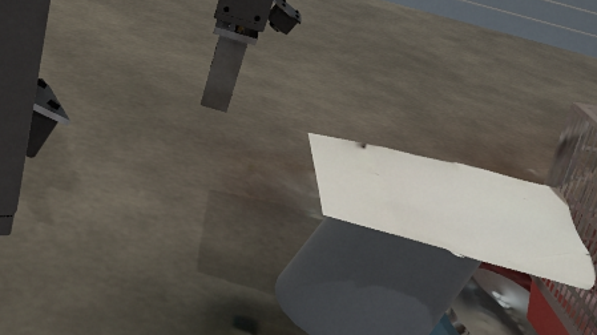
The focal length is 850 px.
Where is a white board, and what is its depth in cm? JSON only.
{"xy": [447, 200], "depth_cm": 104.4}
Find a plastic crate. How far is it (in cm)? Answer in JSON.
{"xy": [560, 170], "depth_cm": 115.8}
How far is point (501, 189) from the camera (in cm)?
111.5
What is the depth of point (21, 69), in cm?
18.6
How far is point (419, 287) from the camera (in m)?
1.08
